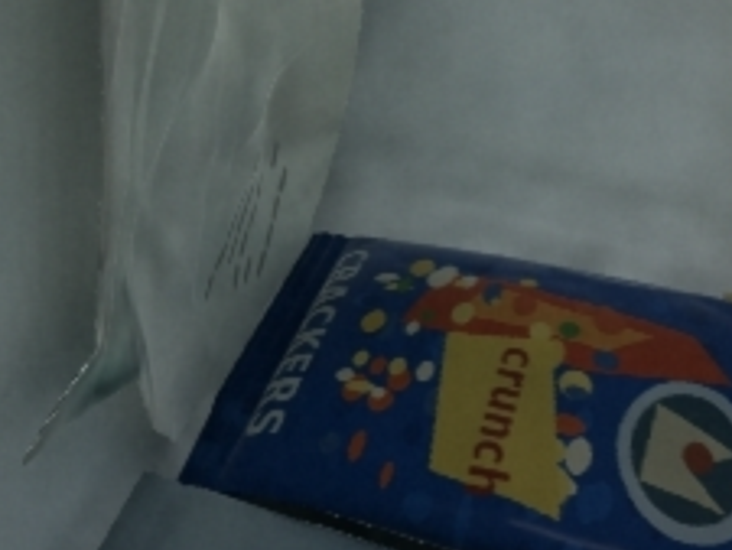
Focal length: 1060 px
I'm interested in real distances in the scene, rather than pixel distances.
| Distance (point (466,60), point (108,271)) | 124 mm. |
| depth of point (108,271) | 119 mm. |
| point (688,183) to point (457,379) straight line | 80 mm. |
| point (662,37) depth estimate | 211 mm. |
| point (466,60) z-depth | 223 mm. |
